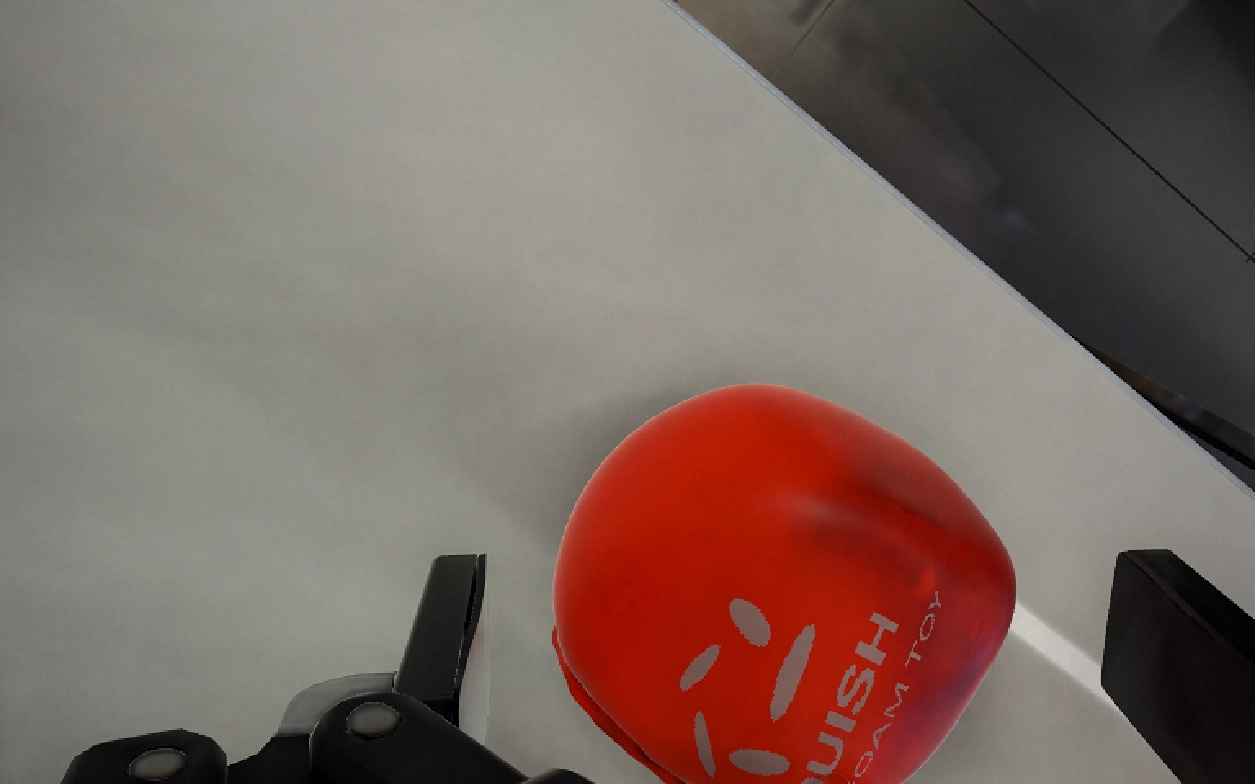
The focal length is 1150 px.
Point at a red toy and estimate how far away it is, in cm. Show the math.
Pixel: (734, 539)
Edges: (588, 480), (955, 725)
Apparent size = √((955 − 588)² + (725 − 480)²) = 441 px
Real size ≈ 5.5 cm
Distance from the camera = focal length × real size / apparent size = 1150 × 5.5 / 441 = 14.3 cm
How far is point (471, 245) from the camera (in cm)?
17.2
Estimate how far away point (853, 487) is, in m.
0.136
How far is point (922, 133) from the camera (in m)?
1.022
